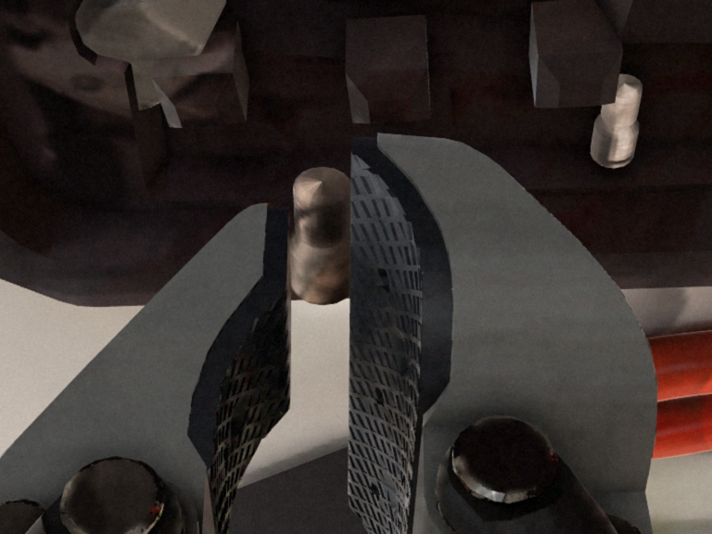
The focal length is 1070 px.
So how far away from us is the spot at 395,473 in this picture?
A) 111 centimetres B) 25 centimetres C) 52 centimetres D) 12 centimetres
D
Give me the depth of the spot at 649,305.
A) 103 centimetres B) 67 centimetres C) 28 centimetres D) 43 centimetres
C
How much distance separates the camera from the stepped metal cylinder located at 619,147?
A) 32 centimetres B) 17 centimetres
B
